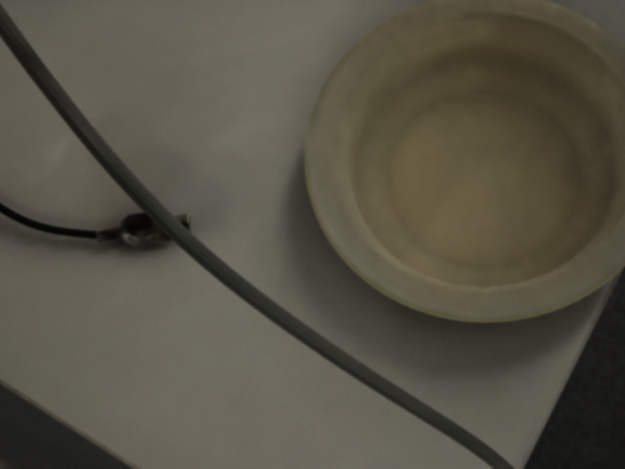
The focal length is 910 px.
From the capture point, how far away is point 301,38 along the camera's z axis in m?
0.476

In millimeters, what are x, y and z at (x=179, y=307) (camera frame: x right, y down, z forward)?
(-64, 35, 435)

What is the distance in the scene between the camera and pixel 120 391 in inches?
16.75

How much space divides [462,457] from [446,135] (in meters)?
0.154

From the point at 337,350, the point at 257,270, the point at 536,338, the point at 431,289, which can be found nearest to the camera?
the point at 337,350

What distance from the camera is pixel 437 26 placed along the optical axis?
0.424 meters

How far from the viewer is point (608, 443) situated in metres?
1.077

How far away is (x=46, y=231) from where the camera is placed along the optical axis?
0.451 meters

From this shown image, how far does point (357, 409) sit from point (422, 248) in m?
0.081

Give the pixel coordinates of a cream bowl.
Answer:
(572, 135)

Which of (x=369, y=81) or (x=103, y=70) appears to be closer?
(x=369, y=81)

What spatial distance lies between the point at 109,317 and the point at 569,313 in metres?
0.216

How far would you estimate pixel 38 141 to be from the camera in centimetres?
48.0

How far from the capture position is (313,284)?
0.428 m

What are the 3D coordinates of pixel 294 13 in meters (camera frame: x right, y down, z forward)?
(-0.009, -0.117, 0.481)

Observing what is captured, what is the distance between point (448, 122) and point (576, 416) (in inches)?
29.50

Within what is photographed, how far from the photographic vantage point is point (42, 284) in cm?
45.1

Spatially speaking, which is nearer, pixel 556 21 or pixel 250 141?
pixel 556 21
